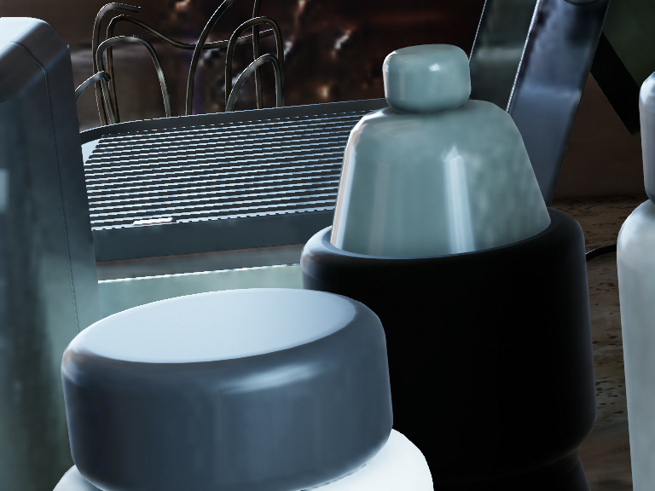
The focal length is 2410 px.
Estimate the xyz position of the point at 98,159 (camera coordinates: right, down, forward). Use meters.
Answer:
(-0.121, -0.045, 1.269)

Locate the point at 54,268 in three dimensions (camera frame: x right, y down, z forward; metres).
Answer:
(-0.104, 0.009, 0.919)

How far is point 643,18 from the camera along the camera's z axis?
1059 mm

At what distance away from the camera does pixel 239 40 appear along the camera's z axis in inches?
57.63

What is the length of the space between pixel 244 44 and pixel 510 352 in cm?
99.5

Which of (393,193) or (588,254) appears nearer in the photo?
(393,193)

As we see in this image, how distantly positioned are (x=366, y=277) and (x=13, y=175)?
0.36 m

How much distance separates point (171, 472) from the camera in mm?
405

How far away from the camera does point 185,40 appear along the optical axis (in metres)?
1.53

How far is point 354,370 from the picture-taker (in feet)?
1.35

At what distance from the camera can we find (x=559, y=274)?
54.6 cm

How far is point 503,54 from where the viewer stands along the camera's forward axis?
53.14 inches

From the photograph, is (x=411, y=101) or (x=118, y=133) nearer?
(x=411, y=101)

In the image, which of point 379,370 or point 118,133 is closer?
point 379,370

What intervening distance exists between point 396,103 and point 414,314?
0.05 metres

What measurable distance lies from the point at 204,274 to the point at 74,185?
116 millimetres

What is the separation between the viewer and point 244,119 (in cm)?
135.0

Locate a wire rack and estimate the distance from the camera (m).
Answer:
[97, 78], 1.391 m
